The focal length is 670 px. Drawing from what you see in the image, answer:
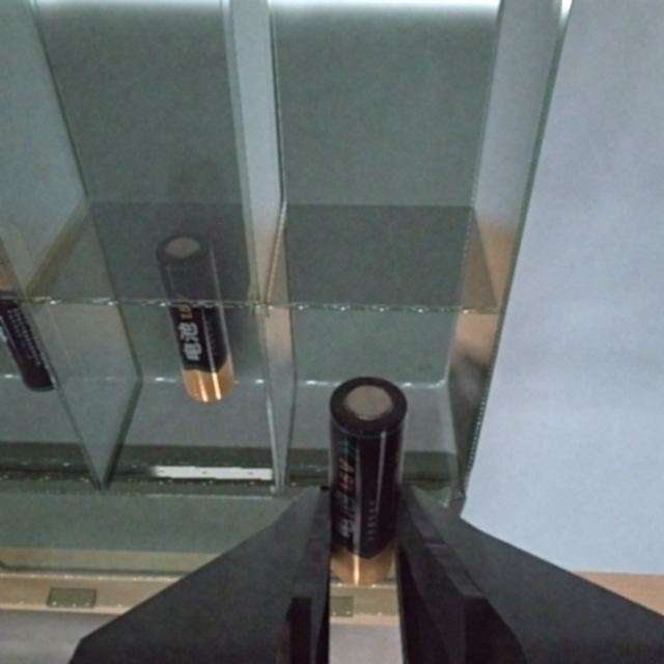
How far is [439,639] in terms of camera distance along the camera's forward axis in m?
0.12

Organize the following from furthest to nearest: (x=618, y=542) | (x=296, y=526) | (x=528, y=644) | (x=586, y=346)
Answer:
(x=618, y=542)
(x=586, y=346)
(x=296, y=526)
(x=528, y=644)

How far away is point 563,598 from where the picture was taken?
0.260 ft

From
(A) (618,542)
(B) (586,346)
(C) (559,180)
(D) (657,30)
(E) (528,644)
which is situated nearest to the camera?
(E) (528,644)

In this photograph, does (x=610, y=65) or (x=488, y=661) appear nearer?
(x=488, y=661)

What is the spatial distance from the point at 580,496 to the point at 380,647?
6.169ft

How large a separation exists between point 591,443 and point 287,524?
0.481 ft

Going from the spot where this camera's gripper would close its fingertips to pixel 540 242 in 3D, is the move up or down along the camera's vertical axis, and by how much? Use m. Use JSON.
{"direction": "up", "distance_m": 0.061}

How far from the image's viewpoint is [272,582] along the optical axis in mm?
84

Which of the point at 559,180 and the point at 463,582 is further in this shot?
the point at 559,180

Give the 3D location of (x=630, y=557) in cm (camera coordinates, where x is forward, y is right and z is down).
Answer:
(26.9, 11.9, 9.0)

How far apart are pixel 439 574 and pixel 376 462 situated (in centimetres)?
3.0

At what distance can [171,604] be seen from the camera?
77mm

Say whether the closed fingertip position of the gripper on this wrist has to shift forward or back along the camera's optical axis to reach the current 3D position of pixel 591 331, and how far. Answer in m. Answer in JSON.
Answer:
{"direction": "forward", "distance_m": 0.045}

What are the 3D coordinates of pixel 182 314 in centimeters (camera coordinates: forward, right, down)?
(17.1, -3.8, -0.4)

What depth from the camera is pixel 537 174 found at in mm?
159

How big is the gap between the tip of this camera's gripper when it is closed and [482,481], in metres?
0.11

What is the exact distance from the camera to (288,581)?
0.277 ft

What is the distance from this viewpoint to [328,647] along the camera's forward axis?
0.12 meters

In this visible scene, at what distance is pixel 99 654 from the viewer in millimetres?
67

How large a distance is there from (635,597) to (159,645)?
1.077 ft

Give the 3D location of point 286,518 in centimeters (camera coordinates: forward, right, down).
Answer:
(11.4, -0.8, 3.2)

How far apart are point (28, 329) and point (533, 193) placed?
13.3 cm

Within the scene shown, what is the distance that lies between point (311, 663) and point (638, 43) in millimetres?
131

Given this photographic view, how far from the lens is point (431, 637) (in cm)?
12.3

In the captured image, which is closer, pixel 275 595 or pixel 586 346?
pixel 275 595

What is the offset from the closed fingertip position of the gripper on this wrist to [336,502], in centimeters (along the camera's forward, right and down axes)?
(-1.5, -0.6, -0.5)
